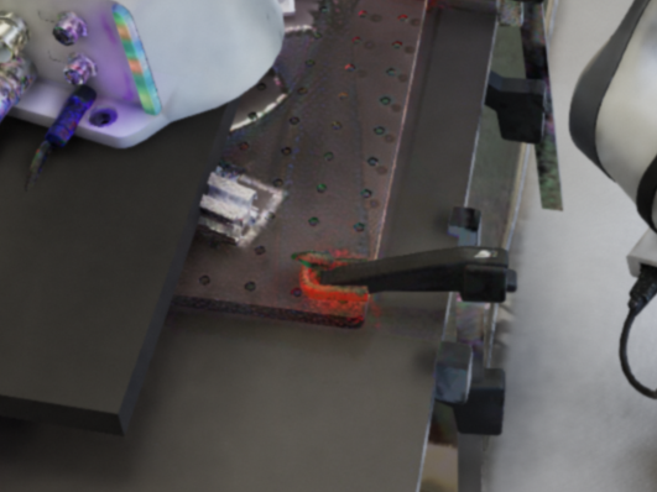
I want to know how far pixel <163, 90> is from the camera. 0.738 metres
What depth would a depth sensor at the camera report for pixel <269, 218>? 0.762 metres
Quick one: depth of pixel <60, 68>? 0.752 metres
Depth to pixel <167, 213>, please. 0.714 metres
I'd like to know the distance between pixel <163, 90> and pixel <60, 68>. 0.063 metres
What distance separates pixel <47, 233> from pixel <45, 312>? 0.051 metres
